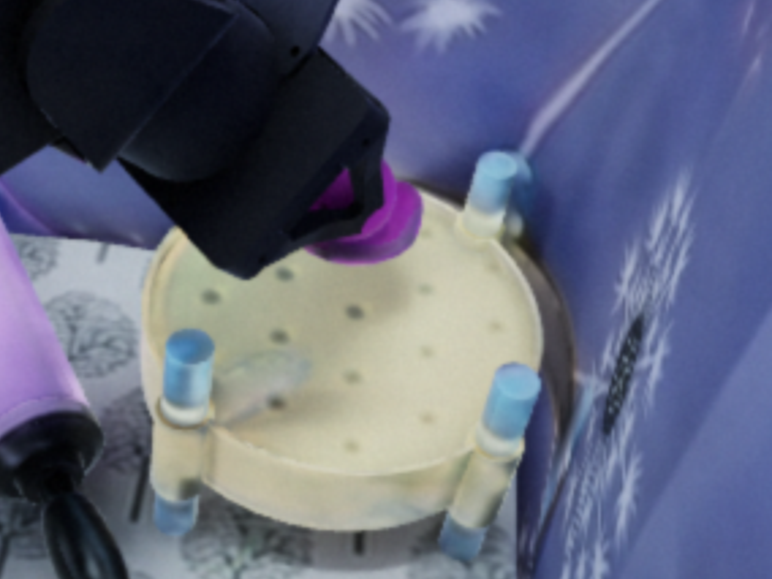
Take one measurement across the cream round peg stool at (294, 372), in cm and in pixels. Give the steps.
Real size ≈ 15.7 cm
Endpoints: (141, 385), (543, 351)
Size in pixels = √((543 − 141)² + (385 − 351)²) = 403 px
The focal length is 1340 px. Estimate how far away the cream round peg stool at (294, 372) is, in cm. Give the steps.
Distance = focal length × real size ÷ size in pixels = 1340 × 15.7 ÷ 403 = 52.2 cm
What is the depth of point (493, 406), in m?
0.47
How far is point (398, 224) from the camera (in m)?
0.49
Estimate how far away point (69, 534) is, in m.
0.47
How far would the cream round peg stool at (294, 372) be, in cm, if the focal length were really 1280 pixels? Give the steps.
Distance = focal length × real size ÷ size in pixels = 1280 × 15.7 ÷ 403 = 49.9 cm
